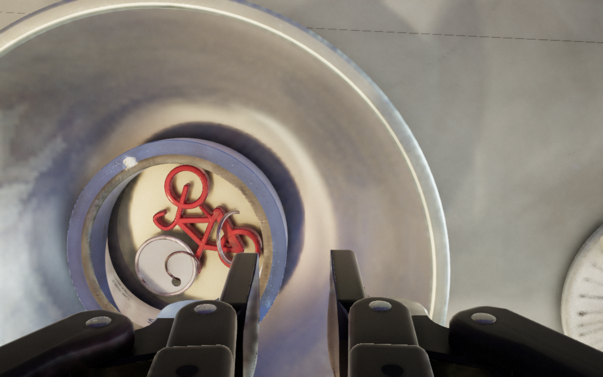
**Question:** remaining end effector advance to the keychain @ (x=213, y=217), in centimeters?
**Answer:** 10.9 centimeters

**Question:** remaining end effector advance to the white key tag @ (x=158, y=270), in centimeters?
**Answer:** 10.9 centimeters

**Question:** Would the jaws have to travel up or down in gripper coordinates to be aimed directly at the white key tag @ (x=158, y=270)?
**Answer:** down

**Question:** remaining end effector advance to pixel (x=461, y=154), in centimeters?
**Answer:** 11.7 centimeters

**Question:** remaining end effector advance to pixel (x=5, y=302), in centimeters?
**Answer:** 7.8 centimeters

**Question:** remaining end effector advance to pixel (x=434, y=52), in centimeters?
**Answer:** 11.9 centimeters

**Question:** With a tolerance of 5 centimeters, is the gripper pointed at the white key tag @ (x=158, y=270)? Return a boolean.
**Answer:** false

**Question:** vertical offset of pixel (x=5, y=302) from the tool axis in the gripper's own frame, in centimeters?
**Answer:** 3.7 centimeters down

